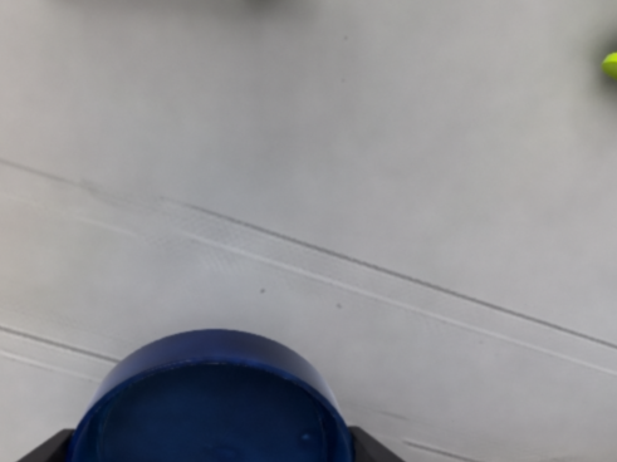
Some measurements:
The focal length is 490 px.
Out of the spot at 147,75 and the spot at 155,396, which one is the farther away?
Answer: The spot at 147,75
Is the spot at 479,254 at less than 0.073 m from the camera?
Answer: Nope
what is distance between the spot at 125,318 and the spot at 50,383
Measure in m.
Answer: Approx. 0.035 m
